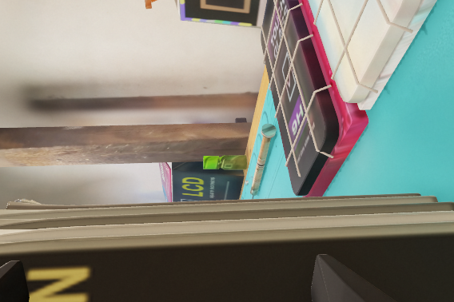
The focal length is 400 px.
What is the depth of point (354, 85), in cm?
19.0
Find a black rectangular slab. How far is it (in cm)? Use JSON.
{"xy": [284, 30], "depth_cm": 28.9}
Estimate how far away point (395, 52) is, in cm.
17.0
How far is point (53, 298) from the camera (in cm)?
10.5
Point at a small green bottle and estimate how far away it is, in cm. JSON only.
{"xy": [217, 164], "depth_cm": 54.6}
